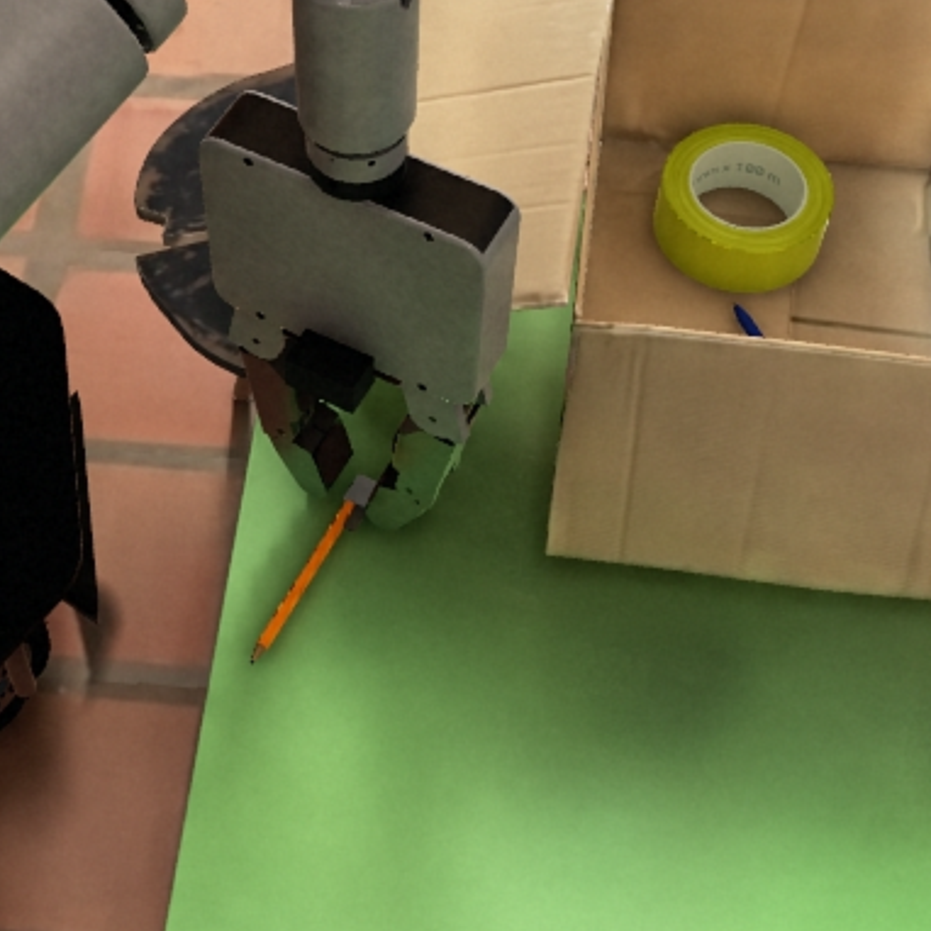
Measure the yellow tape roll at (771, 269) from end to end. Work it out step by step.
Real span ≈ 10.8 cm
Edges: (660, 187), (825, 228)
Span in pixels = √((825 - 660)² + (228 - 187)²) = 170 px
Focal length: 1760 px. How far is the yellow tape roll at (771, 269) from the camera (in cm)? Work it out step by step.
Depth = focal length · real span / span in pixels = 1760 · 10.8 / 170 = 111.8 cm
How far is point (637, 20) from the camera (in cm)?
114.5
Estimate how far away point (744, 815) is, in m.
0.962
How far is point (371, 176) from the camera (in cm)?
79.8
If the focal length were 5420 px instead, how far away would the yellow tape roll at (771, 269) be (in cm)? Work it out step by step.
Depth = focal length · real span / span in pixels = 5420 · 10.8 / 170 = 344.3 cm
